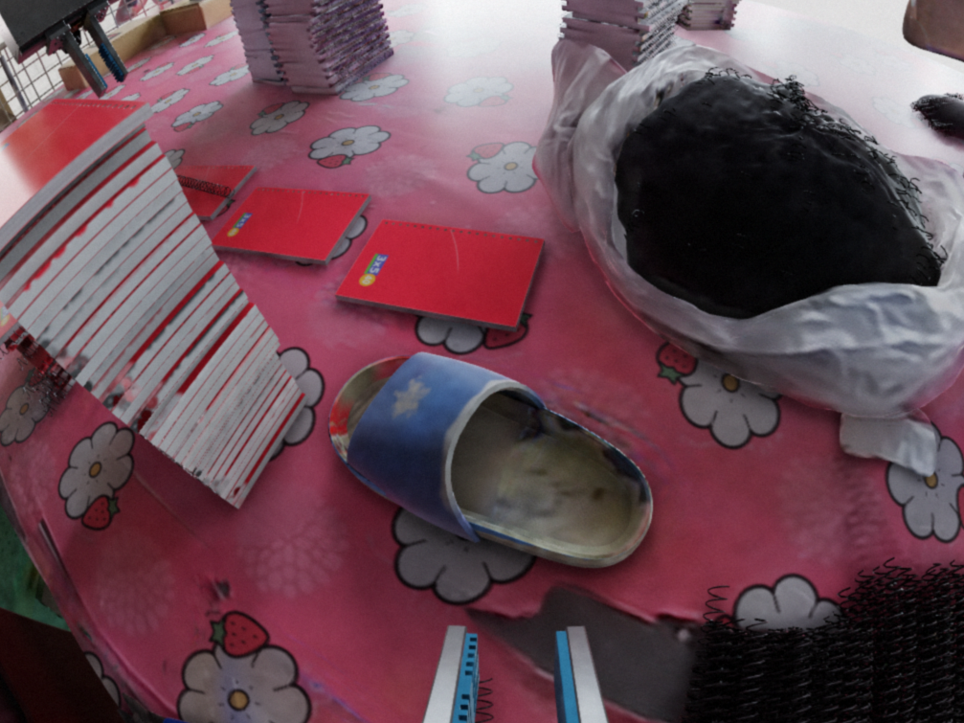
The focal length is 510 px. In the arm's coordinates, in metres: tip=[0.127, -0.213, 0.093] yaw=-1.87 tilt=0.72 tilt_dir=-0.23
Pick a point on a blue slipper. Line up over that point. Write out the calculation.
Blue slipper: at (482, 421)
Where the gripper would land: (526, 658)
Error right in the image ~ -0.022 m
Error up in the image ~ 0.120 m
Image right, in the arm's axes = (cos(yaw), sin(yaw)) = (cos(-1.87), sin(-1.87)) = (-0.295, -0.956)
Image up, in the arm's axes = (-sin(yaw), cos(yaw)) = (0.956, -0.295)
Move = error right * image right + error up * image up = -0.022 * (-0.295, -0.956) + 0.120 * (0.956, -0.295) = (0.121, -0.014) m
Goal = tip + move = (0.127, -0.213) + (0.121, -0.014) = (0.248, -0.227) m
Distance to move = sqrt(0.121**2 + (-0.014)**2) = 0.122 m
Lined up to begin with (within 0.02 m)? 0.122 >= 0.02, so no
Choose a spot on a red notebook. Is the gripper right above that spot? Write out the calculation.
Red notebook: at (471, 294)
Where the gripper would land: (526, 658)
Error right in the image ~ -0.035 m
Error up in the image ~ 0.214 m
Image right, in the arm's axes = (cos(yaw), sin(yaw)) = (cos(-1.87), sin(-1.87)) = (-0.295, -0.956)
Image up, in the arm's axes = (-sin(yaw), cos(yaw)) = (0.956, -0.295)
Move = error right * image right + error up * image up = -0.035 * (-0.295, -0.956) + 0.214 * (0.956, -0.295) = (0.215, -0.030) m
Goal = tip + move = (0.127, -0.213) + (0.215, -0.030) = (0.342, -0.243) m
Distance to move = sqrt(0.215**2 + (-0.030)**2) = 0.217 m
Lined up (within 0.02 m)? 0.217 >= 0.02, so no
